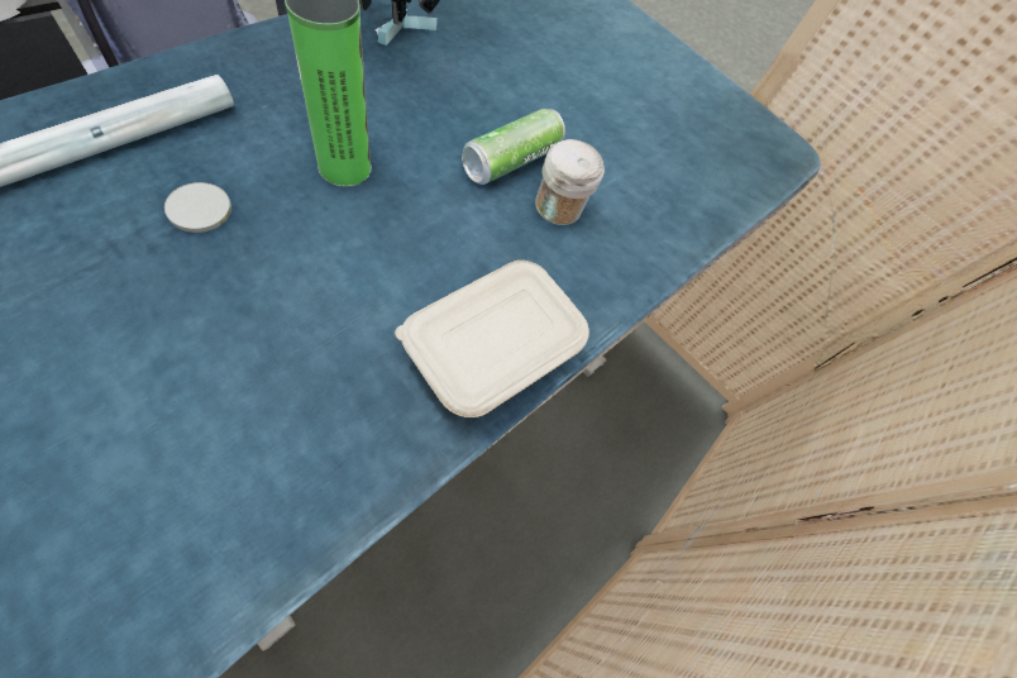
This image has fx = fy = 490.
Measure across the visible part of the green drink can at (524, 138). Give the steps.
Physical span: about 15.5 cm
Edges: (464, 169), (562, 119)
Apparent span = sqrt((562 - 464)^2 + (169 - 119)^2) = 110 px
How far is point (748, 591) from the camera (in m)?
0.658
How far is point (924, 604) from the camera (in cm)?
42.8
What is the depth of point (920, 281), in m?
0.866
